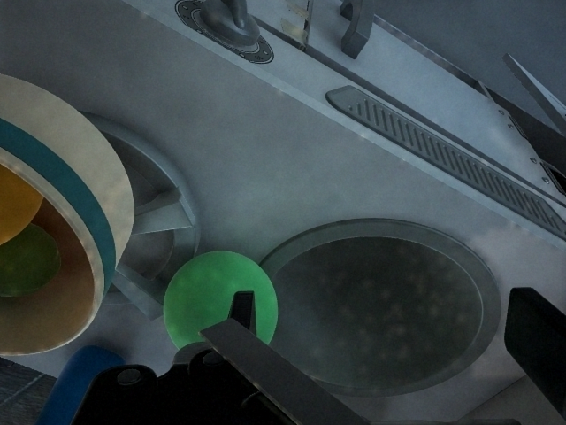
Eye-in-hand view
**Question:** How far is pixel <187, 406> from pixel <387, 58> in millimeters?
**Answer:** 355 millimeters

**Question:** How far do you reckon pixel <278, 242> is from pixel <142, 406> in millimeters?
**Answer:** 195 millimeters

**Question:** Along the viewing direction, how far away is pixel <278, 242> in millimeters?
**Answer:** 294 millimeters

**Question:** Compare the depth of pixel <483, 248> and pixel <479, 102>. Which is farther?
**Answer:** pixel <479, 102>

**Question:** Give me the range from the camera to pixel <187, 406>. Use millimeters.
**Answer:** 107 millimeters

